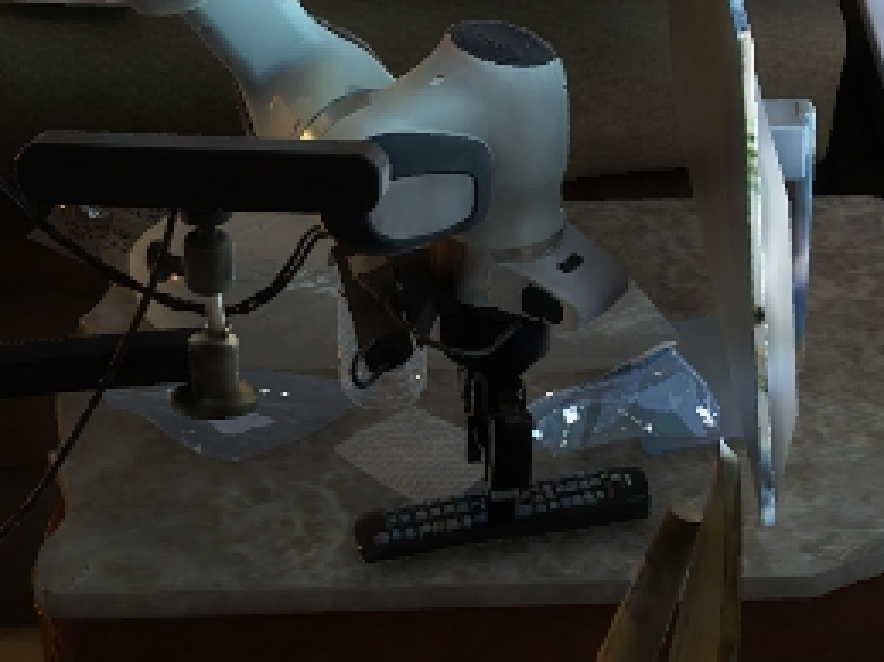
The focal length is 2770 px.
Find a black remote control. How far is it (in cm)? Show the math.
Position in the image: (619, 493)
Edge pixels: (355, 538), (651, 489)
Size in the image = sqrt((651 - 355)^2 + (538 - 489)^2) = 300 px
True size ≈ 20.9 cm
Distance = focal length * true size / size in the image = 2770 * 20.9 / 300 = 193.0 cm
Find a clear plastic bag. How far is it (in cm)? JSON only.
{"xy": [622, 404], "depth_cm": 200.2}
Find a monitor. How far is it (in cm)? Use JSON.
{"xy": [759, 298], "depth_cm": 170.8}
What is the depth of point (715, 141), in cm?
188.1
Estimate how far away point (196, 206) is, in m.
1.32
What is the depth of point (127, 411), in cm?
205.8
